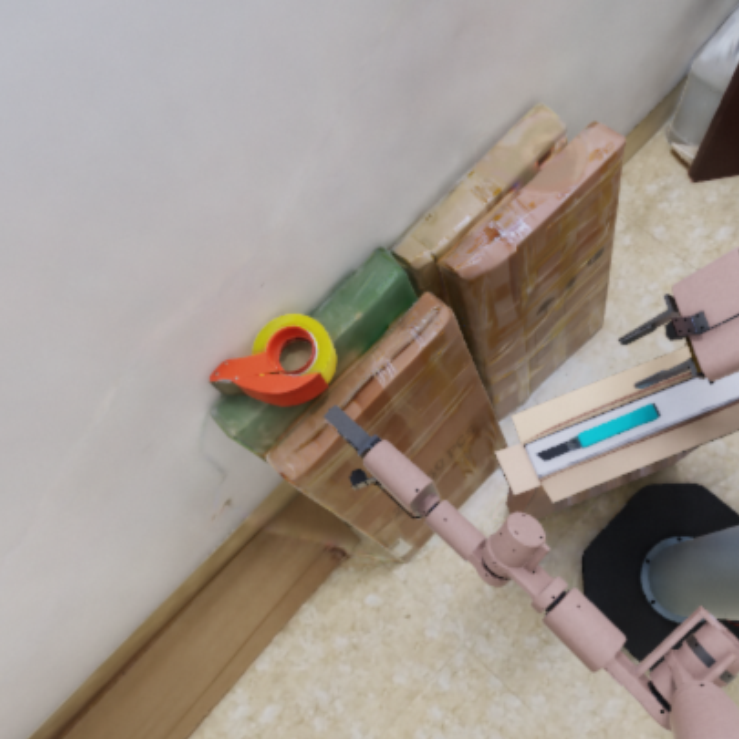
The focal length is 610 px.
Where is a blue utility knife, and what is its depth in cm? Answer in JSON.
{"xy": [597, 435], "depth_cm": 98.2}
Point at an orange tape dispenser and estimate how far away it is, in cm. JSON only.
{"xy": [254, 369], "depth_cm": 96.7}
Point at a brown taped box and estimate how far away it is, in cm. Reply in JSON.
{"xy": [524, 258], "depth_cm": 113.8}
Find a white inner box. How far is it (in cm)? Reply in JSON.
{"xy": [697, 395], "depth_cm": 100.2}
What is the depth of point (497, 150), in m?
1.13
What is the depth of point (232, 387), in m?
0.99
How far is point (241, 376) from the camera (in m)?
0.96
